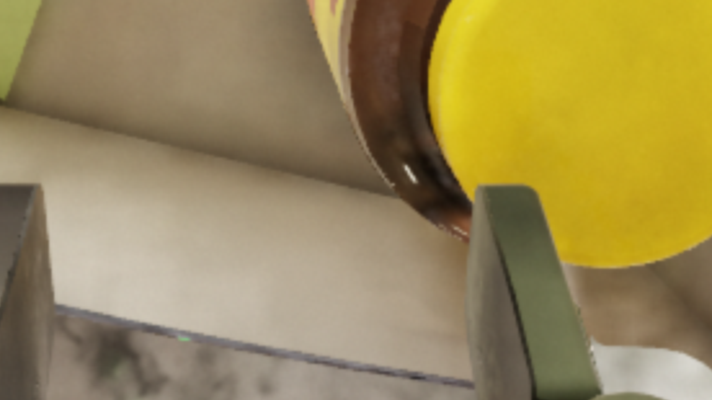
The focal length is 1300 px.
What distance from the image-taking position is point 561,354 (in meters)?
0.123

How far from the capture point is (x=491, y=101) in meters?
0.200

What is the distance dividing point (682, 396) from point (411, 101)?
0.112 metres

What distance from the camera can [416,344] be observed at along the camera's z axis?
28.1 cm

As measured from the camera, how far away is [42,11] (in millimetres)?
351

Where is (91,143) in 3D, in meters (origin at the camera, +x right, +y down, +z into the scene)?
(-0.072, -0.015, 0.350)

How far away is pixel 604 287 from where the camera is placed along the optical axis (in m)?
0.347

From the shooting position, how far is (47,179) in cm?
31.7

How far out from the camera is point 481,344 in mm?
146

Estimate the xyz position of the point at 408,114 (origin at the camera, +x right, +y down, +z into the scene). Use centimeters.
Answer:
(0.9, -1.5, 23.0)

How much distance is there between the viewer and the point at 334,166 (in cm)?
37.1

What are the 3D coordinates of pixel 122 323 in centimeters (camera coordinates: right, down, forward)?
(-4.6, 2.5, 25.8)

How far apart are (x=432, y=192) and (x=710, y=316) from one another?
0.126 metres

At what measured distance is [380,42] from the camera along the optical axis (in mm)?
230

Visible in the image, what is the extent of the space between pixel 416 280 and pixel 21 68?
0.126 meters
